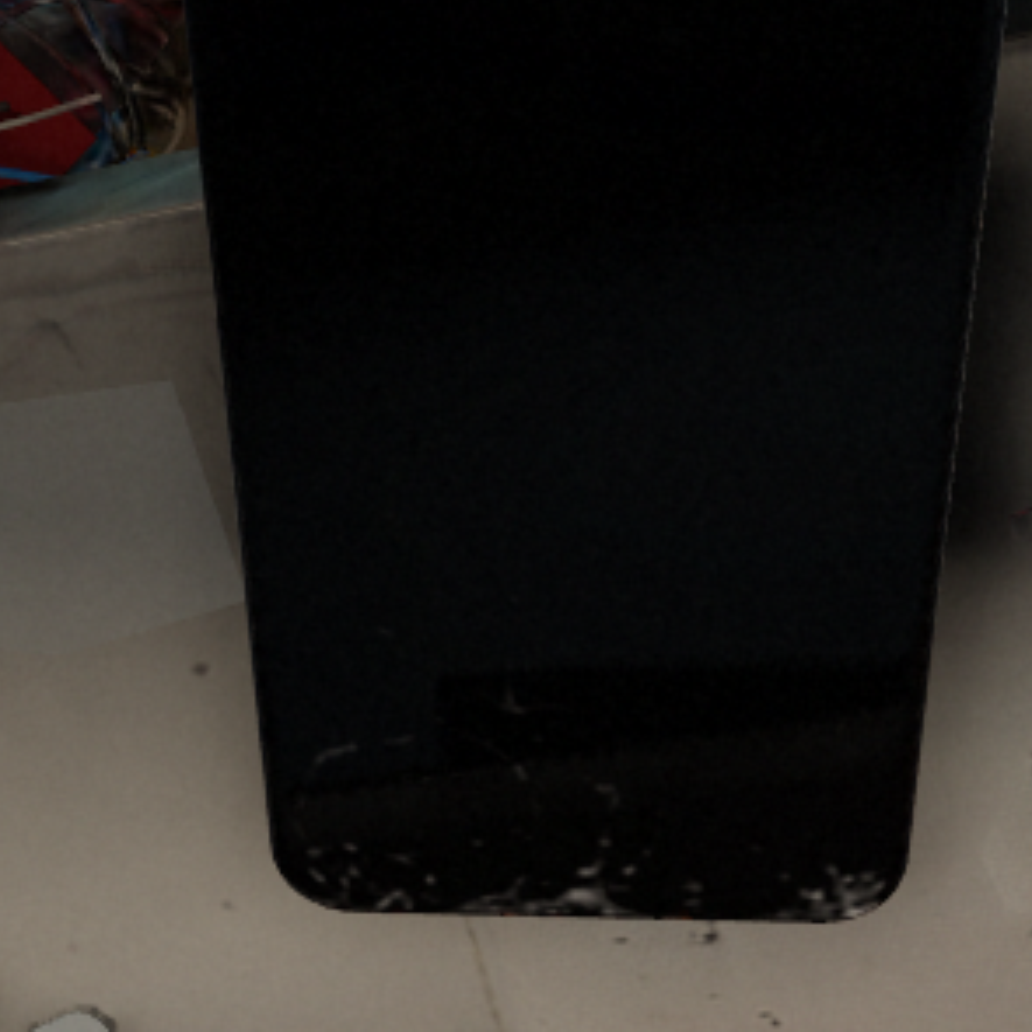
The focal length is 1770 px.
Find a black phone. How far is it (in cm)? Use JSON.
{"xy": [673, 435], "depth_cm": 18.2}
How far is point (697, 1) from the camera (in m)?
0.16
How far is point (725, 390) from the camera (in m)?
0.18
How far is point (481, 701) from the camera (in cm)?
19.9
